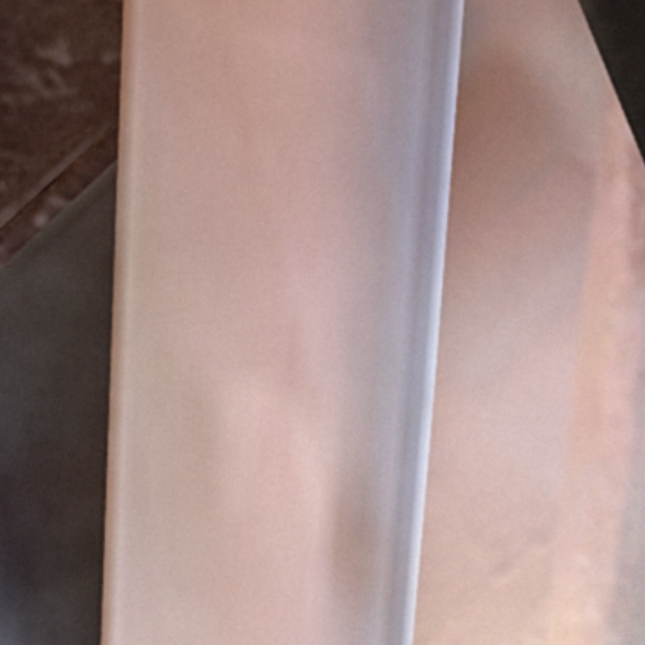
Estimate the distance from the camera to the spot at pixel (397, 5). I need it in inches.
4.2 inches
Estimate the distance from the camera to the spot at pixel (533, 154). I need it in inches.
6.7 inches
Estimate the distance from the camera to the spot at pixel (65, 225). I need it in inches.
6.7 inches
Estimate the distance from the camera to the spot at pixel (568, 93). I need it in inches.
6.6 inches
Estimate the distance from the camera to the spot at pixel (506, 498). I need it in inches.
7.0 inches
Estimate the distance from the camera to the spot at pixel (574, 369). I need it in inches.
6.9 inches
